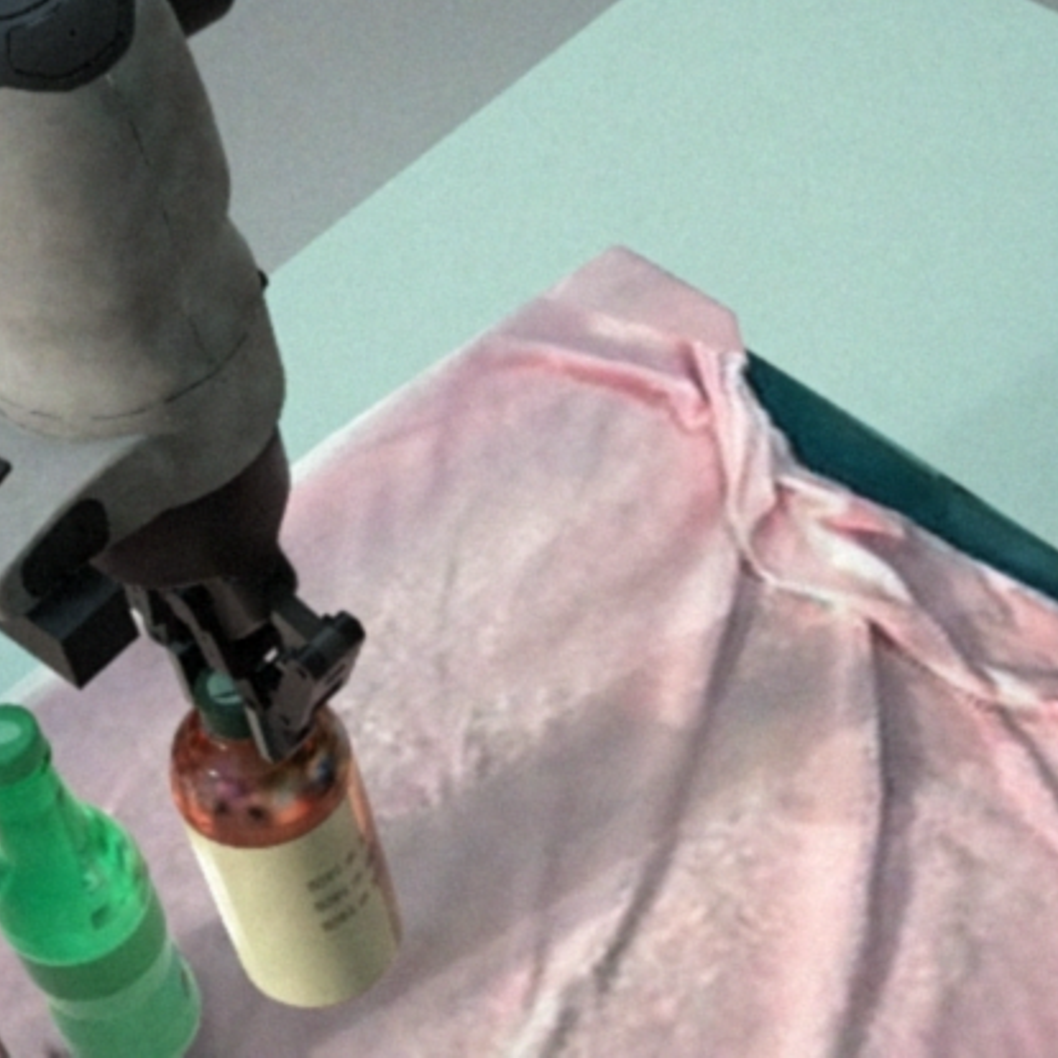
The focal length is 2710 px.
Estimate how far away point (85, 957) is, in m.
1.079
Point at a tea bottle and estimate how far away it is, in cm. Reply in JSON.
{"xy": [302, 918], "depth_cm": 101.9}
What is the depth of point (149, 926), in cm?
110.3
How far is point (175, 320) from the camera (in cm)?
76.5
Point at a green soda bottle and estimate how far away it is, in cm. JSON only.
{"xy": [65, 898], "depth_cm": 105.8}
